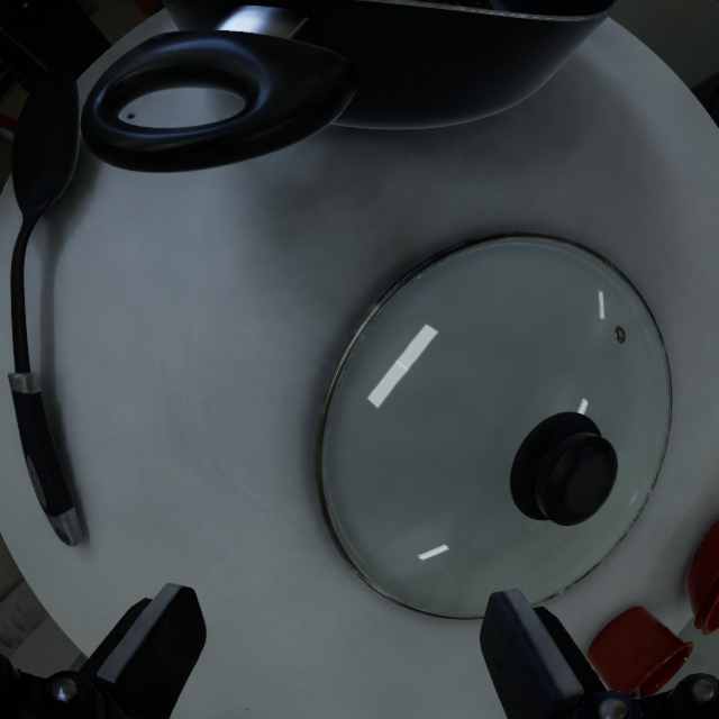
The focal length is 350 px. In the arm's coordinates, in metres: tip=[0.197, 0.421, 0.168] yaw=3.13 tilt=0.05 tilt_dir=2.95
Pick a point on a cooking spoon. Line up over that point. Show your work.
Cooking spoon: pixel (56, 132)
Going straight down, the gripper lands at: (341, 478)
Offset right in the picture ≈ -0.207 m
Offset up in the picture ≈ 0.220 m
Picture right, in the arm's axes = (cos(yaw), sin(yaw)) = (cos(3.13), sin(3.13)) = (-1.000, 0.012)
Picture up, in the arm's axes = (-sin(yaw), cos(yaw)) = (-0.012, -1.000)
Move = offset right × picture right + offset up × picture up = -0.207 × (-1.000, 0.012) + 0.220 × (-0.012, -1.000) = (0.204, -0.222) m
New position = tip + move = (0.197, 0.421) + (0.204, -0.222) = (0.401, 0.199) m
Length of the move = √(0.204² + (-0.222)²) = 0.301 m
Lined up before the move (within 0.02 m)? 0.301 ≥ 0.02, so no
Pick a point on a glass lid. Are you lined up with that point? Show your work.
Glass lid: pixel (516, 419)
Going straight down, the gripper lands at: (341, 478)
Offset right in the picture ≈ 0.082 m
Offset up in the picture ≈ 0.031 m
Picture right, in the arm's axes = (cos(yaw), sin(yaw)) = (cos(3.13), sin(3.13)) = (-1.000, 0.012)
Picture up, in the arm's axes = (-sin(yaw), cos(yaw)) = (-0.012, -1.000)
Move = offset right × picture right + offset up × picture up = 0.082 × (-1.000, 0.012) + 0.031 × (-0.012, -1.000) = (-0.082, -0.030) m
New position = tip + move = (0.197, 0.421) + (-0.082, -0.030) = (0.115, 0.391) m
Length of the move = √((-0.082)² + (-0.030)²) = 0.087 m
Lined up (within 0.02 m)? 0.087 ≥ 0.02, so no
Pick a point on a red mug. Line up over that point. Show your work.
Red mug: pixel (620, 644)
Going straight down, the gripper lands at: (341, 478)
Offset right in the picture ≈ 0.242 m
Offset up in the picture ≈ -0.195 m
Picture right, in the arm's axes = (cos(yaw), sin(yaw)) = (cos(3.13), sin(3.13)) = (-1.000, 0.012)
Picture up, in the arm's axes = (-sin(yaw), cos(yaw)) = (-0.012, -1.000)
Move = offset right × picture right + offset up × picture up = 0.242 × (-1.000, 0.012) + (-0.195) × (-0.012, -1.000) = (-0.240, 0.198) m
New position = tip + move = (0.197, 0.421) + (-0.240, 0.198) = (-0.043, 0.619) m
Length of the move = √((-0.240)² + 0.198²) = 0.311 m
Lined up before the move (within 0.02 m)? 0.311 ≥ 0.02, so no
